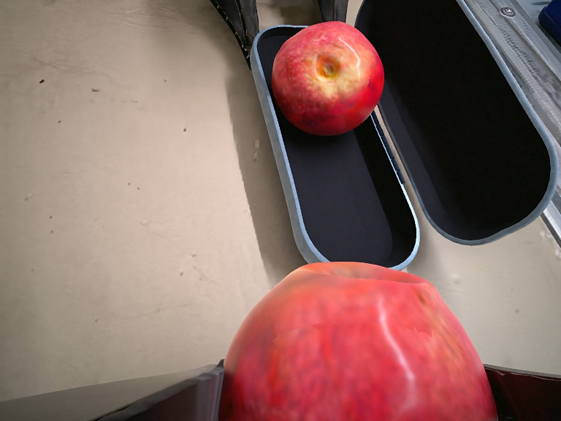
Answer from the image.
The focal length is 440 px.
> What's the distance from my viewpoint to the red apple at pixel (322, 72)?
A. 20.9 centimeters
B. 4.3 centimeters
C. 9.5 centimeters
A
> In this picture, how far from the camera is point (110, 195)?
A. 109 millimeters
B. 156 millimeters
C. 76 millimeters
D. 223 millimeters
D
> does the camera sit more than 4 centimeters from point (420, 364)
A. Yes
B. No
A
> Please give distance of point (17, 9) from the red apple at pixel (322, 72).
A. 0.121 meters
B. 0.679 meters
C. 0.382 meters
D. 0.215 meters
D
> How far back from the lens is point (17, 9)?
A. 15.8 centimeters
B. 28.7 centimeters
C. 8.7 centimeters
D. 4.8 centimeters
B
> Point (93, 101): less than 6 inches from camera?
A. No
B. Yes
A
